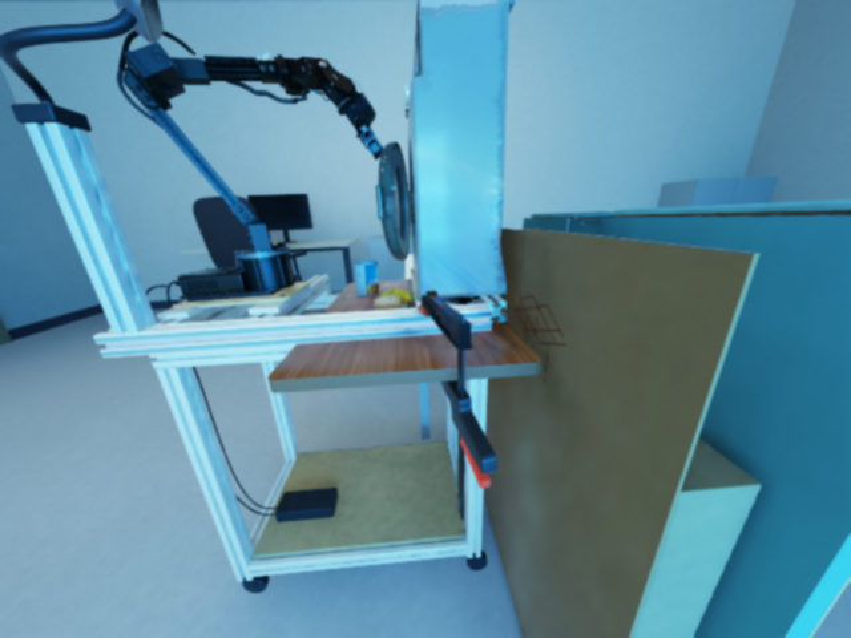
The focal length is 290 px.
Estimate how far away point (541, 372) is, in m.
0.486
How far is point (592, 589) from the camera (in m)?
0.375
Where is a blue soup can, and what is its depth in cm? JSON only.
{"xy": [370, 283], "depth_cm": 75.6}
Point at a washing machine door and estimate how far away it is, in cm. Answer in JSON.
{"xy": [388, 208], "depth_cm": 56.1}
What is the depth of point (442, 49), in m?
0.422
